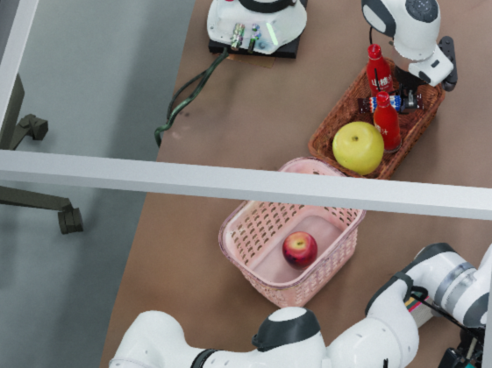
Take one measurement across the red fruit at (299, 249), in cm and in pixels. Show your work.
Real size ≈ 7.5 cm
Edge pixels: (287, 262), (313, 237)
Apparent size = √((313 − 287)² + (262 − 237)²) = 36 px
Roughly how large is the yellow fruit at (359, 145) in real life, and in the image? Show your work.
Real size ≈ 10.9 cm
Edge pixels: (335, 135), (382, 156)
Apparent size = √((382 − 335)² + (156 − 135)²) = 51 px
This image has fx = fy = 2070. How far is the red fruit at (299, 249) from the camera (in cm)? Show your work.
Distance from the camera = focal length × real size ÷ apparent size = 2070 × 7.5 ÷ 36 = 431.2 cm
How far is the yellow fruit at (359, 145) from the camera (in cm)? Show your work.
Distance from the camera = focal length × real size ÷ apparent size = 2070 × 10.9 ÷ 51 = 442.4 cm
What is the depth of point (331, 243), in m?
4.35
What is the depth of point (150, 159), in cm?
539.8
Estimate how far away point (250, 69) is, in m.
4.64
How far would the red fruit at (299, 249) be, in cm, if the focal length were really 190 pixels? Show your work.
Distance from the camera = focal length × real size ÷ apparent size = 190 × 7.5 ÷ 36 = 39.6 cm
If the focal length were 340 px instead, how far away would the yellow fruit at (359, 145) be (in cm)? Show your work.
Distance from the camera = focal length × real size ÷ apparent size = 340 × 10.9 ÷ 51 = 72.7 cm
